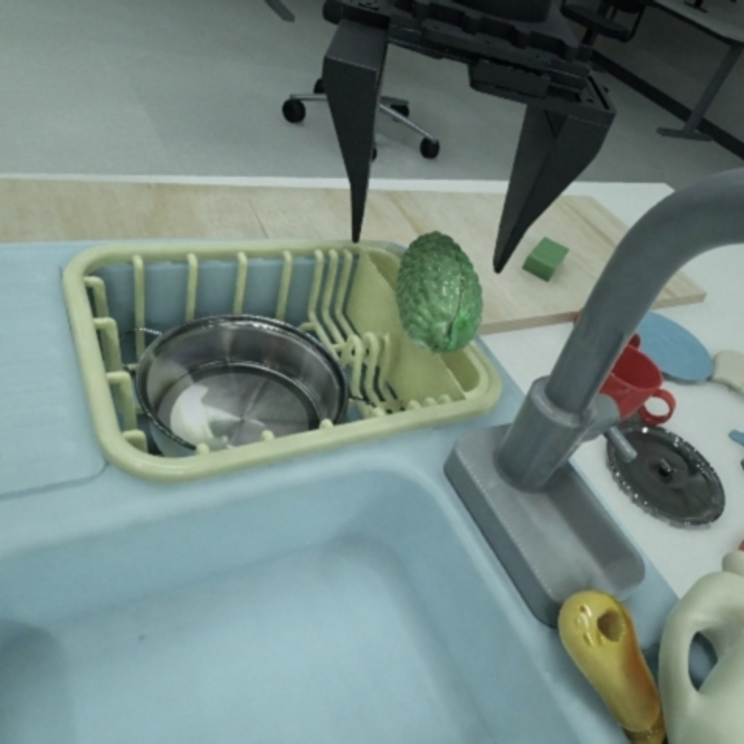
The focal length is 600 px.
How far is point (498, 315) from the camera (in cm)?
52.9
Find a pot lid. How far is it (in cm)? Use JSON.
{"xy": [657, 475], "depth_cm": 45.3}
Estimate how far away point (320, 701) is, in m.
0.24
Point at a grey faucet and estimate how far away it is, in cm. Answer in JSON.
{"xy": [563, 561], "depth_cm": 22.4}
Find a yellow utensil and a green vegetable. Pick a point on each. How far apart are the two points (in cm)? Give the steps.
Yellow utensil: at (599, 657), depth ≈ 19.4 cm
Green vegetable: at (440, 299), depth ≈ 27.8 cm
Offset in the image plane ≈ 13.6 cm
Depth offset = 27.8 − 19.4 = 8.4 cm
Straight-line distance = √(offset in the image plane² + depth offset²) = √(13.6² + 8.4²) = 16.0 cm
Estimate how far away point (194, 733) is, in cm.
21.5
